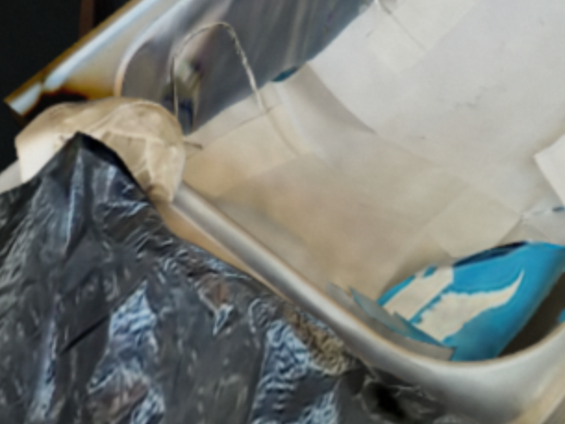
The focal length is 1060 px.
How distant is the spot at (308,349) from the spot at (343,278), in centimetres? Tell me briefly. Roughly 20.7 cm in a straight line.
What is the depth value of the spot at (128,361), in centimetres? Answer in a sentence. The depth is 66.4 cm.
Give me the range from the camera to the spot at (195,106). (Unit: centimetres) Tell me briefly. Roughly 91.9 cm from the viewpoint.
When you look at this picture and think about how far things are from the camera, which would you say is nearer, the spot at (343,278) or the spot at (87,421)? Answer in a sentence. It's the spot at (87,421).
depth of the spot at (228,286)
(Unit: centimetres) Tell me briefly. Roughly 66.8 cm.
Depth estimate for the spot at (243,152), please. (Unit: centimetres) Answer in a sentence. The camera is 88.5 cm from the spot at (243,152).
